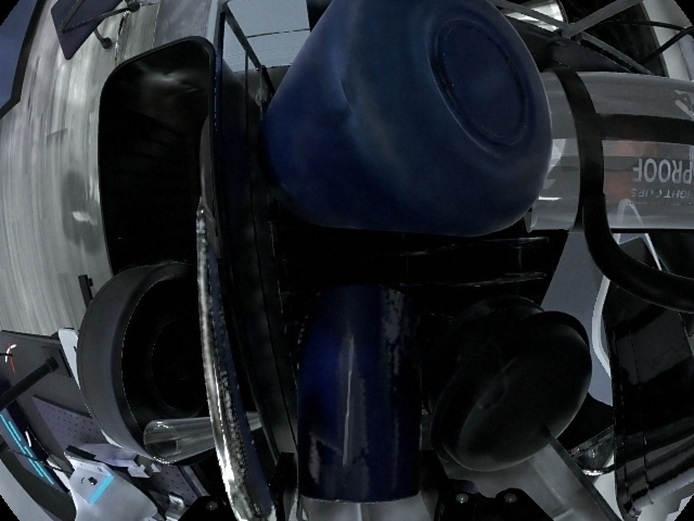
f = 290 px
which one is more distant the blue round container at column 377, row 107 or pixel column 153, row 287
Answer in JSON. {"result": "pixel column 153, row 287"}
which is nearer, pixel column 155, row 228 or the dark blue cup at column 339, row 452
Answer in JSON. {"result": "dark blue cup at column 339, row 452"}
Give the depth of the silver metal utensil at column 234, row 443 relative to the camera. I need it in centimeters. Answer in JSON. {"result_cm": 5.6}
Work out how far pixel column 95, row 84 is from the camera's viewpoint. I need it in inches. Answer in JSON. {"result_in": 35.3}
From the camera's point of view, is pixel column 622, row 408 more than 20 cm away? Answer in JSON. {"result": false}
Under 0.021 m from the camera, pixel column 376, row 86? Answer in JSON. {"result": false}
